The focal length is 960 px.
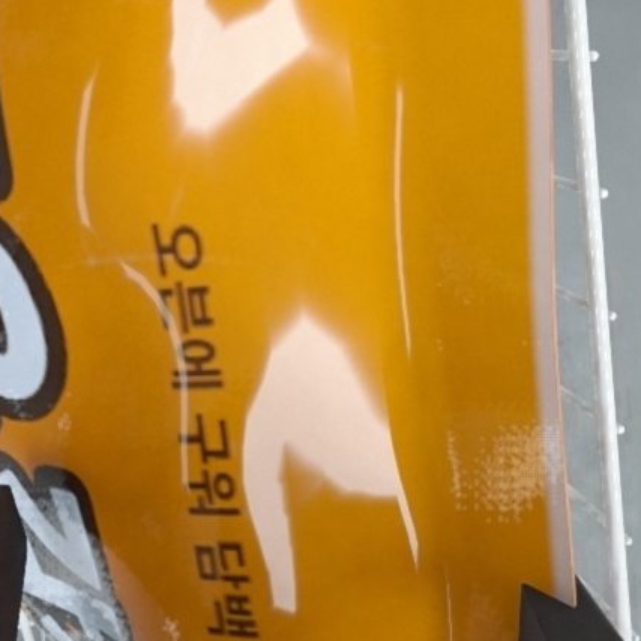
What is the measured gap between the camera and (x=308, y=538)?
0.109 meters

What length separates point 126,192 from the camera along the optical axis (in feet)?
0.344

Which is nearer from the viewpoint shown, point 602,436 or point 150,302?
point 150,302

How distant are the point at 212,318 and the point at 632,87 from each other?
51.03 inches

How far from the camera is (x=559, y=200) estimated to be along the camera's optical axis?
1308 mm

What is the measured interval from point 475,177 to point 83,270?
0.047 meters

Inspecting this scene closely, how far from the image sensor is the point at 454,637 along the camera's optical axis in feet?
0.355

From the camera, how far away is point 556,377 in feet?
0.290

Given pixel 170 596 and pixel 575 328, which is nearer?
pixel 170 596

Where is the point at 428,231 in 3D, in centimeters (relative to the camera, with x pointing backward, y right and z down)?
(-9.5, 1.1, -0.9)

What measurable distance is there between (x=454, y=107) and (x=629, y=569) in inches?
61.33

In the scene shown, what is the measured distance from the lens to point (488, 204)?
90 millimetres

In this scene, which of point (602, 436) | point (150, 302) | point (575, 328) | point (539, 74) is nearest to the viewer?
point (539, 74)

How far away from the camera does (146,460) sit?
0.114 m

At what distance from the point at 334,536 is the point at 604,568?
4.942 feet

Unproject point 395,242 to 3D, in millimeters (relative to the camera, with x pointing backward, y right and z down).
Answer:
(-97, 8, -8)

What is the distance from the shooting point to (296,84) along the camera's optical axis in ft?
0.315
